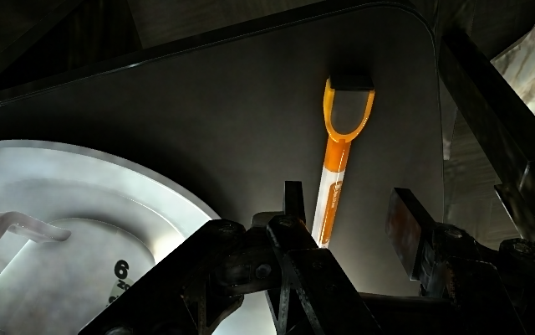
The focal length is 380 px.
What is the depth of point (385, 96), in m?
0.162
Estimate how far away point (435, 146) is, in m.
0.179
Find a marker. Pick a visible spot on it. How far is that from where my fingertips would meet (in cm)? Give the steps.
Where the fingertips would meet: pixel (342, 202), depth: about 16.9 cm
Marker: pixel (324, 209), depth: about 19.5 cm
Ahead = object depth - fingertip depth = 19.5 - 16.9 = 2.6 cm
Right of the fingertips: about -0.4 cm
Down from the fingertips: about 0.6 cm
Total distance = sqrt(ahead^2 + right^2 + down^2) = sqrt(2.6^2 + (-0.4)^2 + 0.6^2) = 2.7 cm
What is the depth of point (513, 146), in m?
0.528
